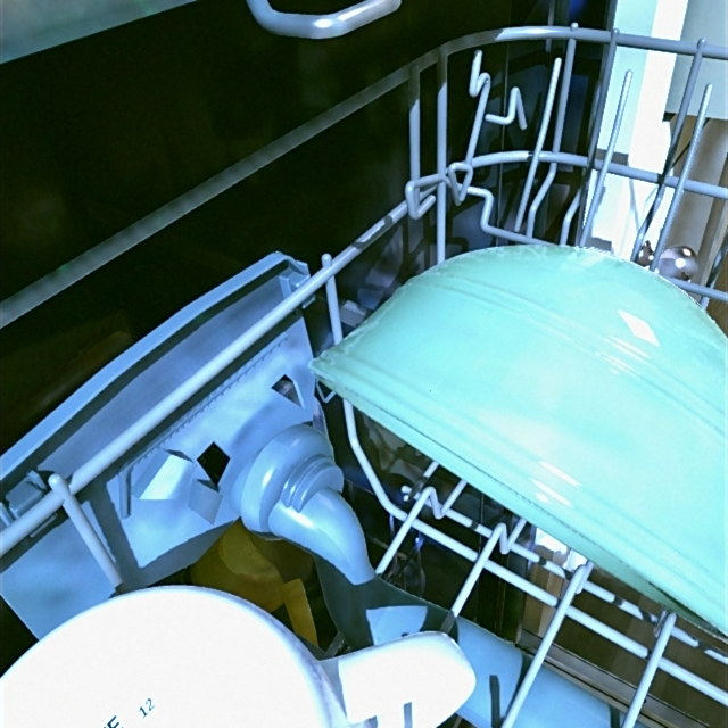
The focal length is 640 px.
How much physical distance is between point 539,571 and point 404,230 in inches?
14.57

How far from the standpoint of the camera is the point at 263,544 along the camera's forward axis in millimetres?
577

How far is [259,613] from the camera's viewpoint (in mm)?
149

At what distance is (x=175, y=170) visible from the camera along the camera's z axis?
50.0 centimetres

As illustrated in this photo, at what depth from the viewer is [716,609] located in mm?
142

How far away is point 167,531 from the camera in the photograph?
8.47 inches

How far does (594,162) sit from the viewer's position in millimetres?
281

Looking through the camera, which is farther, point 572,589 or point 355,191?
point 355,191

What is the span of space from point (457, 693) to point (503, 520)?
315mm

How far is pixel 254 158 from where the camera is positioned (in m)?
0.184

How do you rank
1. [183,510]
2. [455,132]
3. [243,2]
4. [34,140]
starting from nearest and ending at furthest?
1. [183,510]
2. [455,132]
3. [243,2]
4. [34,140]

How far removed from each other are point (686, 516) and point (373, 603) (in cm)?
12.9

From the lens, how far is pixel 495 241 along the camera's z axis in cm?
36.2

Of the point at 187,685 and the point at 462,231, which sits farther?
the point at 462,231

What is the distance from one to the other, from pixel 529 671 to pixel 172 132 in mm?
426

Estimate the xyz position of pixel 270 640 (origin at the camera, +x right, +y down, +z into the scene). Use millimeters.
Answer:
(-21, 61, 143)

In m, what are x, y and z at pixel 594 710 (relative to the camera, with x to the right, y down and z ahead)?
(0.076, 0.115, 0.213)
